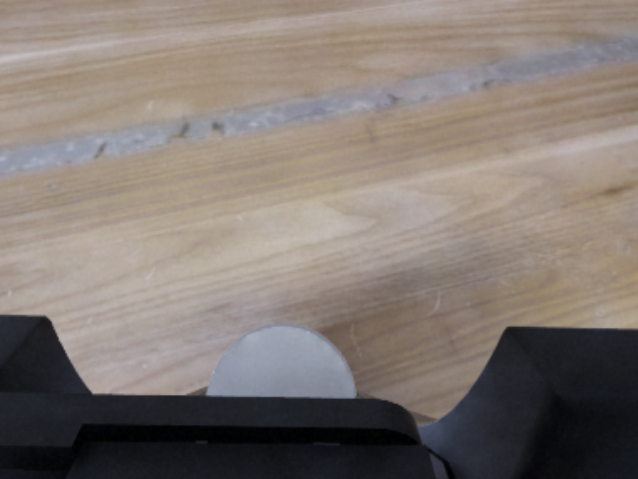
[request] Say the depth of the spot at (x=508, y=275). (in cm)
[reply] Approximately 29.3 centimeters.
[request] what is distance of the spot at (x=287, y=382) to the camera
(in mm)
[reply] The spot at (x=287, y=382) sits about 111 millimeters away.
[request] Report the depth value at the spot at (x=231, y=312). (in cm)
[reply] 27.0 centimeters or so.
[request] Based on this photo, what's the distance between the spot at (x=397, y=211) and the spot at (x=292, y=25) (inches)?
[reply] Somewhere around 7.5 inches.
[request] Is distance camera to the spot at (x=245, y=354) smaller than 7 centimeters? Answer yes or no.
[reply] no
